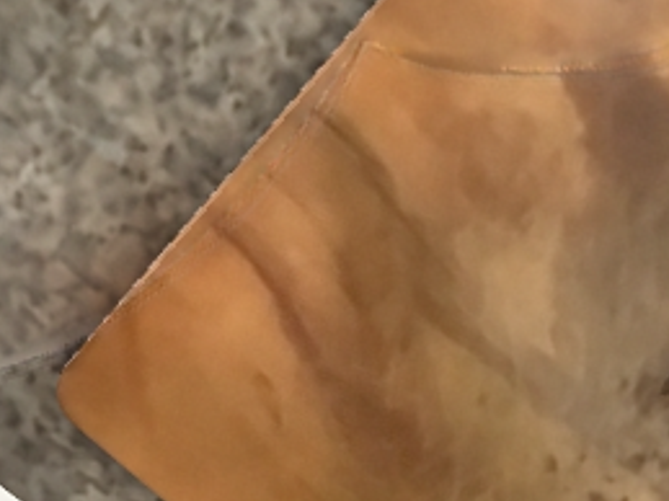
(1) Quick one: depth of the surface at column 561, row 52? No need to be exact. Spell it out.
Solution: Eleven centimetres
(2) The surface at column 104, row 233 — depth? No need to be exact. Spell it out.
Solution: Twelve centimetres
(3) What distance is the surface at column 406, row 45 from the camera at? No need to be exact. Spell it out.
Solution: Eleven centimetres
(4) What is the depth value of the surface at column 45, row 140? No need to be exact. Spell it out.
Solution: Twelve centimetres
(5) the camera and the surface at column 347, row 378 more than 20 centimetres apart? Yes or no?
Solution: No
